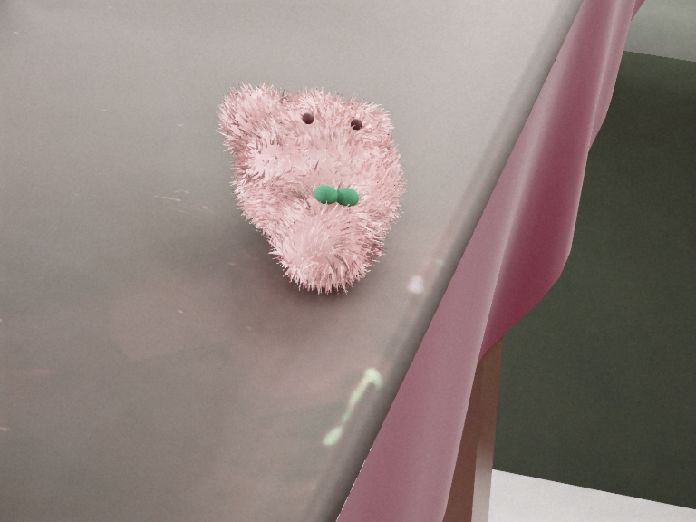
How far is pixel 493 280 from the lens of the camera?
2.285 ft

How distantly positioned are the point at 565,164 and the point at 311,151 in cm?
26.6

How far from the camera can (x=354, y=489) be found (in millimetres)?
518

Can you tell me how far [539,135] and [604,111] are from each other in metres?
0.229

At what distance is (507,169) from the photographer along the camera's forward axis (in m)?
0.647

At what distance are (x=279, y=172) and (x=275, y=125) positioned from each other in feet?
0.052

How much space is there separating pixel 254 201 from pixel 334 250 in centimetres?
2.9

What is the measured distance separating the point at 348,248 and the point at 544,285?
0.303 metres

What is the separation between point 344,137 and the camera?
57.1 centimetres

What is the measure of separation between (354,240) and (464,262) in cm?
5.6

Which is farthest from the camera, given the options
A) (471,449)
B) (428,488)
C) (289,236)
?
(471,449)

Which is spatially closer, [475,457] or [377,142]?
[377,142]

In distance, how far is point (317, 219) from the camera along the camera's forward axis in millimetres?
557

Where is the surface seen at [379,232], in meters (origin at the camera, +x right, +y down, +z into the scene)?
(0.008, -0.007, 0.573)

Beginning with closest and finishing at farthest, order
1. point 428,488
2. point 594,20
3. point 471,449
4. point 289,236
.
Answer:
point 289,236
point 428,488
point 594,20
point 471,449

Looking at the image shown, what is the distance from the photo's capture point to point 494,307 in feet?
2.645

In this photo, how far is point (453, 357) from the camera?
2.102 ft

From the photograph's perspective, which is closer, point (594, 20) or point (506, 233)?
point (506, 233)

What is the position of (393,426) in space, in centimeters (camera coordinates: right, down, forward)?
(1.1, 4.1, 55.5)

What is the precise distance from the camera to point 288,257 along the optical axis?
56.3 centimetres

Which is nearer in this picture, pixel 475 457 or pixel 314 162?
pixel 314 162

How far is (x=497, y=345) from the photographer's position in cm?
130.6

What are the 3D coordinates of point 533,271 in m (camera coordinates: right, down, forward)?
(0.069, 0.004, 0.835)
